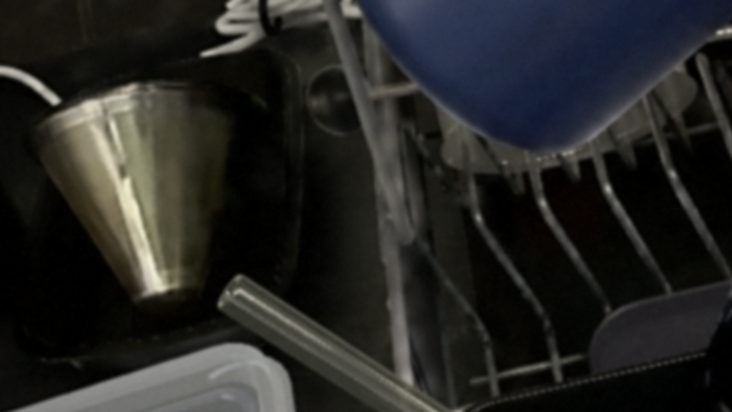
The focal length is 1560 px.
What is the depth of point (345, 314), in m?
0.683
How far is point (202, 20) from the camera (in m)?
0.869
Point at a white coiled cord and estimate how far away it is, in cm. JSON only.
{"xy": [259, 10], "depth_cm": 81.9}
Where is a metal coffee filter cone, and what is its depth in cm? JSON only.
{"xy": [172, 160], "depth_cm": 67.1}
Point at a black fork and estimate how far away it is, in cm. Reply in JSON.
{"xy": [731, 371], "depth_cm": 41.9}
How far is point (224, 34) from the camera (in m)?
0.847
